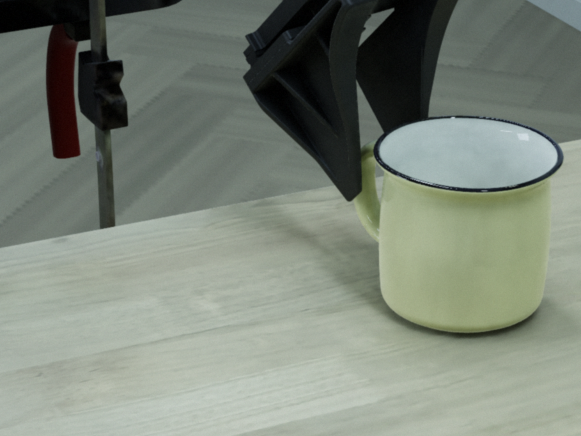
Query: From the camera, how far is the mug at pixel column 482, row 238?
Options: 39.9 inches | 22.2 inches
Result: 39.9 inches
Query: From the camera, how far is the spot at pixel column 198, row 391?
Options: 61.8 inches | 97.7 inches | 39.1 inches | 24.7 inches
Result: 39.1 inches
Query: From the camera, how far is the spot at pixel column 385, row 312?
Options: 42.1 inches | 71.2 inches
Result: 42.1 inches
